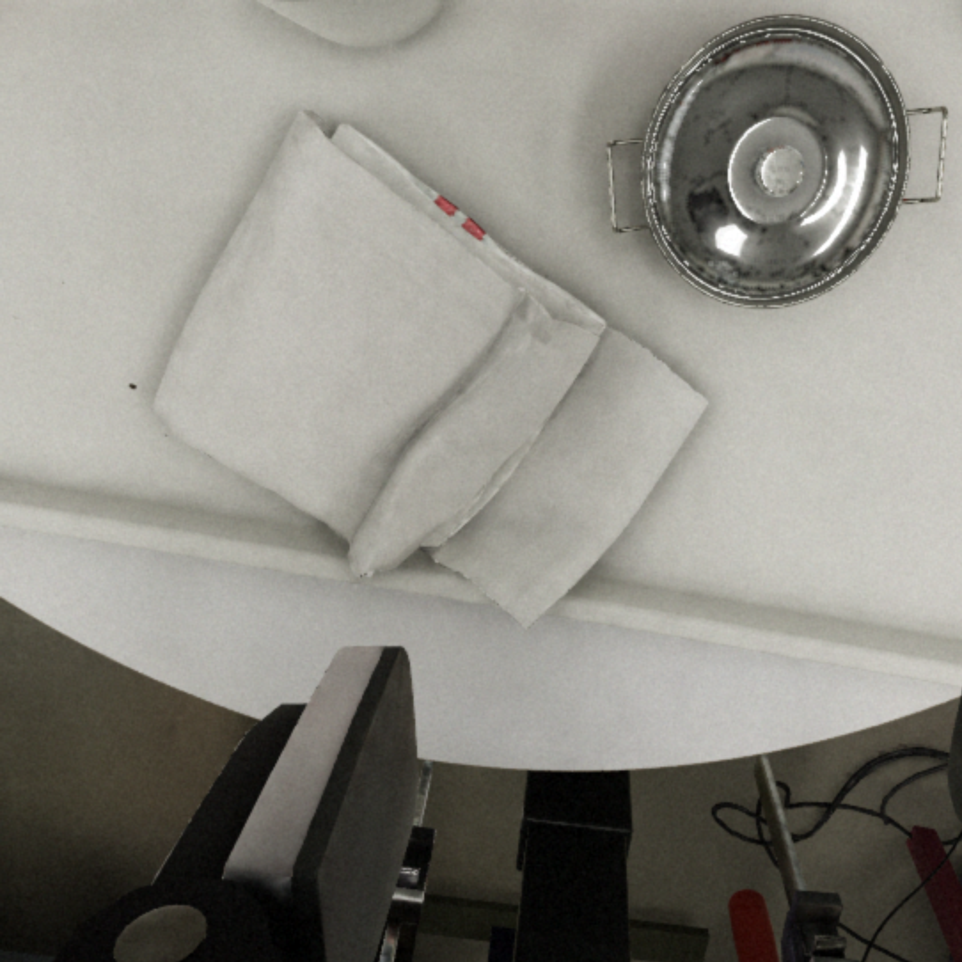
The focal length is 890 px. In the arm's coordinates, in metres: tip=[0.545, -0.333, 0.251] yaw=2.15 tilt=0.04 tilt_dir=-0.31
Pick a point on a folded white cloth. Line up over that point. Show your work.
Folded white cloth: at (377, 421)
Going straight down, the gripper lands at: (618, 311)
Error right in the picture ~ -0.105 m
Error up in the picture ~ -0.044 m
Picture right, in the arm's axes = (cos(yaw), sin(yaw)) = (cos(2.15), sin(2.15)) = (-0.547, 0.837)
Picture up, in the arm's axes = (-sin(yaw), cos(yaw)) = (-0.837, -0.547)
Move = error right * picture right + error up * picture up = -0.105 * (-0.547, 0.837) + (-0.044) * (-0.837, -0.547) = (0.094, -0.064) m
Goal = tip + move = (0.545, -0.333) + (0.094, -0.064) = (0.639, -0.397) m
Distance to move = sqrt(0.094**2 + (-0.064)**2) = 0.114 m
Lined up before moving (within 0.02 m)? 0.114 >= 0.02, so no
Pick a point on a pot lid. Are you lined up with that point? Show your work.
Pot lid: at (749, 171)
Going straight down, the gripper lands at: (618, 311)
Error right in the picture ~ 0.046 m
Error up in the picture ~ 0.055 m
Picture right, in the arm's axes = (cos(yaw), sin(yaw)) = (cos(2.15), sin(2.15)) = (-0.547, 0.837)
Picture up, in the arm's axes = (-sin(yaw), cos(yaw)) = (-0.837, -0.547)
Move = error right * picture right + error up * picture up = 0.046 * (-0.547, 0.837) + 0.055 * (-0.837, -0.547) = (-0.071, 0.008) m
Goal = tip + move = (0.545, -0.333) + (-0.071, 0.008) = (0.474, -0.325) m
Distance to move = sqrt((-0.071)**2 + 0.008**2) = 0.071 m
Lined up (within 0.02 m)? 0.071 >= 0.02, so no
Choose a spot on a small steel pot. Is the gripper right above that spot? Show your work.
Small steel pot: at (788, 20)
Going straight down, the gripper lands at: (618, 311)
Error right in the picture ~ 0.057 m
Error up in the picture ~ 0.103 m
Picture right, in the arm's axes = (cos(yaw), sin(yaw)) = (cos(2.15), sin(2.15)) = (-0.547, 0.837)
Picture up, in the arm's axes = (-sin(yaw), cos(yaw)) = (-0.837, -0.547)
Move = error right * picture right + error up * picture up = 0.057 * (-0.547, 0.837) + 0.103 * (-0.837, -0.547) = (-0.117, -0.009) m
Goal = tip + move = (0.545, -0.333) + (-0.117, -0.009) = (0.428, -0.342) m
Distance to move = sqrt((-0.117)**2 + (-0.009)**2) = 0.117 m
Lined up (within 0.02 m)? 0.117 >= 0.02, so no
